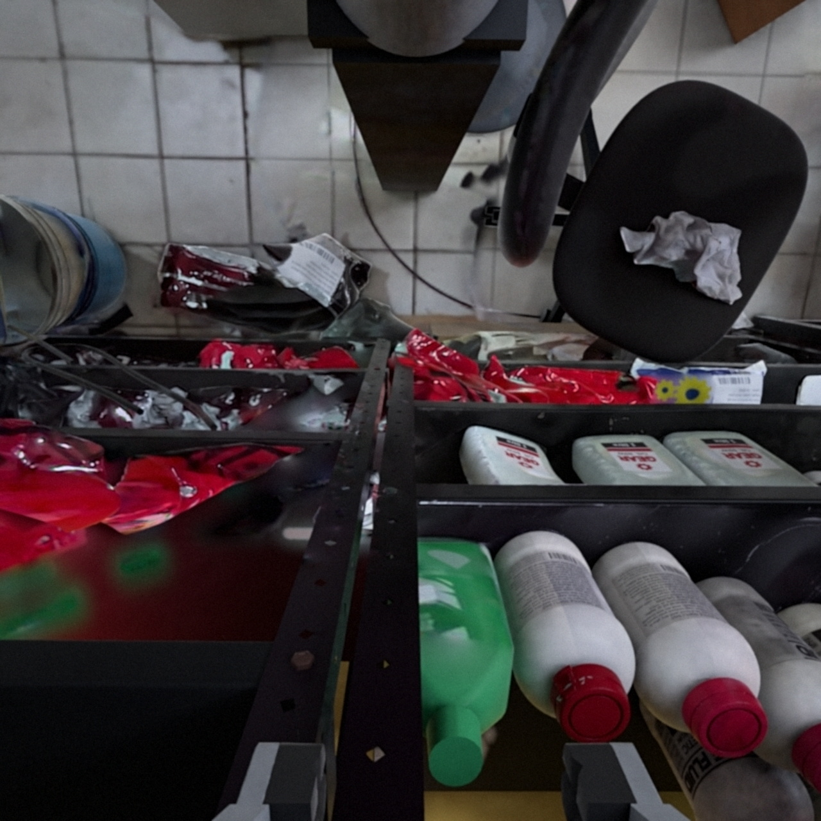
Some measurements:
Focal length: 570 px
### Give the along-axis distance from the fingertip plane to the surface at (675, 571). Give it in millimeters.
281

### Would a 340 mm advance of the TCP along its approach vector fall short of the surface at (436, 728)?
no

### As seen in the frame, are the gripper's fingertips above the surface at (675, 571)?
no

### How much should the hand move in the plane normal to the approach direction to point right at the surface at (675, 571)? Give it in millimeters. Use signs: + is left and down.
-191, 104

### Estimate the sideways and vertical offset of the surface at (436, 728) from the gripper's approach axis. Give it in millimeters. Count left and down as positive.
-6, 118

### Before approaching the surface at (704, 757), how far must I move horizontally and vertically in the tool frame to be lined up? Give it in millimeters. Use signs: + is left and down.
-207, 230

